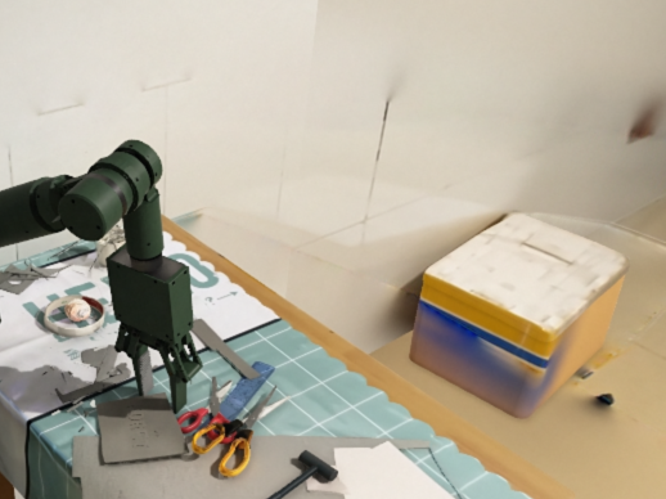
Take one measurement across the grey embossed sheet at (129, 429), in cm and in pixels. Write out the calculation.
Actual size ≈ 9.7 cm
Edges: (101, 434), (178, 422)
Size in the image = sqrt((178 - 101)^2 + (434 - 422)^2) = 78 px
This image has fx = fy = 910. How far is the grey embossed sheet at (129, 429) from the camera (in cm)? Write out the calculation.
Distance = focal length * actual size / size in the image = 910 * 9.7 / 78 = 113.2 cm
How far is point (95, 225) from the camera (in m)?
0.895
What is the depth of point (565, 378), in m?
2.640
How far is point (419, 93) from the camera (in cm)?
227.1
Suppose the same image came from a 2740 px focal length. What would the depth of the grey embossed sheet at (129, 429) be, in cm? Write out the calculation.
Distance = focal length * actual size / size in the image = 2740 * 9.7 / 78 = 340.7 cm
